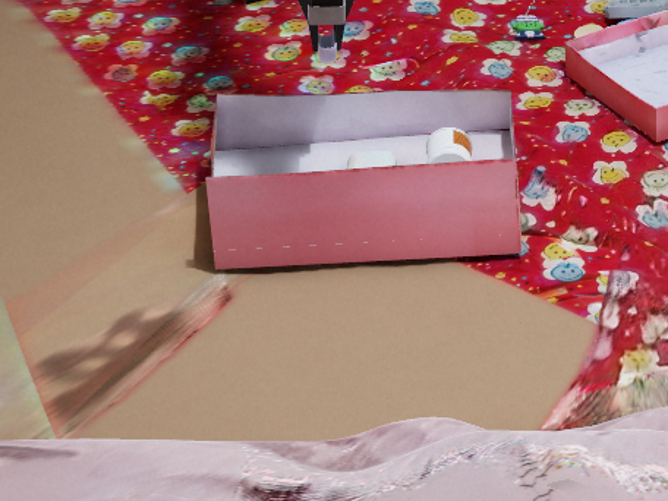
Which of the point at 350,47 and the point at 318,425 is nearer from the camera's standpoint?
the point at 318,425

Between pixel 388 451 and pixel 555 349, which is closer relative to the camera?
pixel 388 451

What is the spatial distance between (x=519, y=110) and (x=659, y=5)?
0.713 feet

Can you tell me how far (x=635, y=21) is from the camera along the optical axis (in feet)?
11.393

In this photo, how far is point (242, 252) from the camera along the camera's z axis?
3.190m

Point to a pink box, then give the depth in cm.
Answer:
(324, 210), 316.9 cm

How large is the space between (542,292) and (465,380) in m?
0.139

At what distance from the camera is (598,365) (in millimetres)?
3057

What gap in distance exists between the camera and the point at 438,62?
11.470 feet

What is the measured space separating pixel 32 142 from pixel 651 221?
60.3cm

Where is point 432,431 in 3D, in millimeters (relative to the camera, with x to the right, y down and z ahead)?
(77, 142, 2804)

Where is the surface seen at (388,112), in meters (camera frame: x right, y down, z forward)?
(0.051, -0.128, 3.311)

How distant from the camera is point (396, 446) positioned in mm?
2787

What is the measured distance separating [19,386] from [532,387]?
1.441ft

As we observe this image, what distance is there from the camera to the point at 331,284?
10.434 ft

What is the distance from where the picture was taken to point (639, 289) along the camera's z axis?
10.321 ft

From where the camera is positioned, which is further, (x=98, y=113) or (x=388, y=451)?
(x=98, y=113)

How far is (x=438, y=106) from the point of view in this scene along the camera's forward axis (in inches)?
130.10
